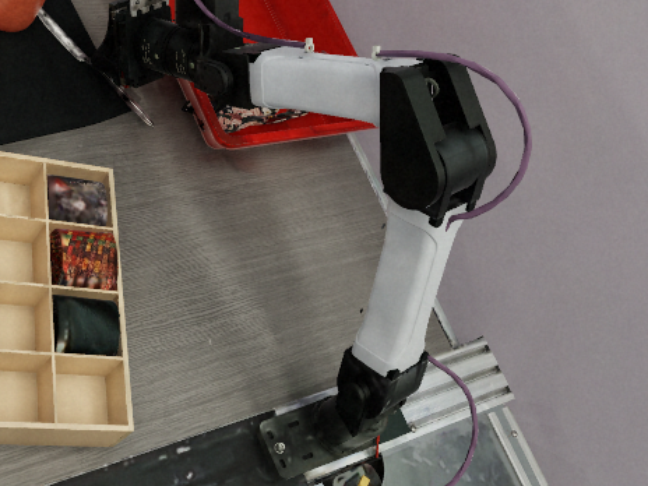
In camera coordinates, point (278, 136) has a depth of 120.2 centimetres.
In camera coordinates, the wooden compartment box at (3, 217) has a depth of 96.0 centimetres.
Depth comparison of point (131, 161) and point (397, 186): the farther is point (131, 161).
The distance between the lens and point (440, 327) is 130.8 centimetres.
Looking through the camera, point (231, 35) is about 103.3 centimetres away.
